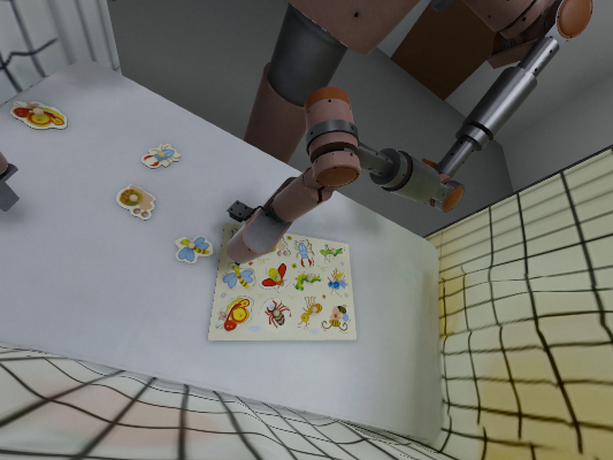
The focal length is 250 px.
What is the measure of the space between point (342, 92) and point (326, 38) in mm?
349

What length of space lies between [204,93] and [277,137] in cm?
113.7

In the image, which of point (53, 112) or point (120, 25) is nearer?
point (53, 112)

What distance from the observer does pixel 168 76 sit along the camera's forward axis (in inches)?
60.93

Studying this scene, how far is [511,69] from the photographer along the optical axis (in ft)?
1.399

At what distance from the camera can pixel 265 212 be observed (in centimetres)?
36.1

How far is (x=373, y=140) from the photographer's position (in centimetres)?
215.1

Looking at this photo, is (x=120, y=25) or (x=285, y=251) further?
(x=120, y=25)

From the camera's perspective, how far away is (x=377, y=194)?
1.894m

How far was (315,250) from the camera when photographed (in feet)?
1.938

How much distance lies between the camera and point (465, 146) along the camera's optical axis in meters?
0.463

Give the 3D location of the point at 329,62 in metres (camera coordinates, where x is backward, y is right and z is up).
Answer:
(-0.581, 0.056, 0.390)

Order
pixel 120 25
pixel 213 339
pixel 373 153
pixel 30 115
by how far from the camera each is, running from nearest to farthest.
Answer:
pixel 373 153 < pixel 213 339 < pixel 30 115 < pixel 120 25

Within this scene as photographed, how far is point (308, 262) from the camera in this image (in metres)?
0.574

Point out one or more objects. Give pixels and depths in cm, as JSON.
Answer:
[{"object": "wooden insect puzzle board", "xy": [244, 299], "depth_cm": 48.9}]

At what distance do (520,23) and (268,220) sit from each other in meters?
0.595

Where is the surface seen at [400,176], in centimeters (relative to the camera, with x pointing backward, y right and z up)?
(-32.7, 12.8, 7.2)

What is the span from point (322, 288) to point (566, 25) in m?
0.663
